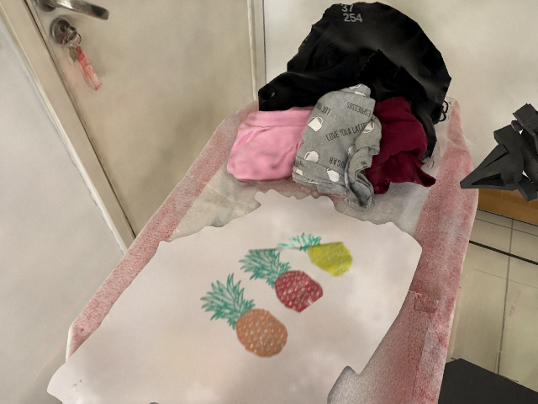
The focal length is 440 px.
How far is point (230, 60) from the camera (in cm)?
153.8
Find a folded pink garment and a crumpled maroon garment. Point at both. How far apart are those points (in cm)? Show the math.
Folded pink garment: at (268, 150), depth: about 96.0 cm
Crumpled maroon garment: at (392, 114), depth: about 90.3 cm
Difference in the image plane: about 26.1 cm
Depth difference = 96.0 - 90.3 = 5.7 cm
Distance = sqrt(difference in the image plane^2 + depth difference^2) = sqrt(26.1^2 + 5.7^2) = 26.7 cm
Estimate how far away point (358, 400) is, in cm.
69.6
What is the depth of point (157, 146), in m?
1.256
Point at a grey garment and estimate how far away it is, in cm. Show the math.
Position in the image: (322, 158)
Opposite edges: (329, 193), (363, 84)
Size in the image = sqrt((363 - 329)^2 + (193 - 84)^2) = 114 px
True size: about 22.7 cm
Depth = focal length * true size / size in the image = 440 * 22.7 / 114 = 87.6 cm
